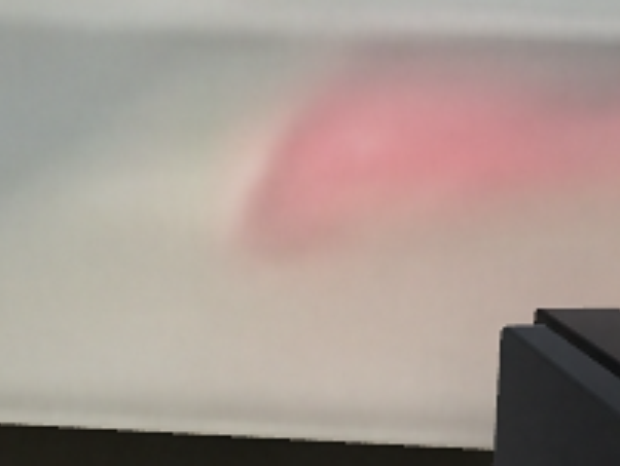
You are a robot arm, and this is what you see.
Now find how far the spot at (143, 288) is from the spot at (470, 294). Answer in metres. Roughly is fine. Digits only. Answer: 0.04
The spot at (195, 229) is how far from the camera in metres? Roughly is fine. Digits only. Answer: 0.13
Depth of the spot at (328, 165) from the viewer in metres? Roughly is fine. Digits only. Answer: 0.13
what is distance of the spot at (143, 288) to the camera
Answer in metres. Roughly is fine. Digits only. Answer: 0.13
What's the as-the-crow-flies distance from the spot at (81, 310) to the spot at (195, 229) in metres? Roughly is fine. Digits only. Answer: 0.02
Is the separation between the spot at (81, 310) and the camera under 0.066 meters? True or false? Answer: False.
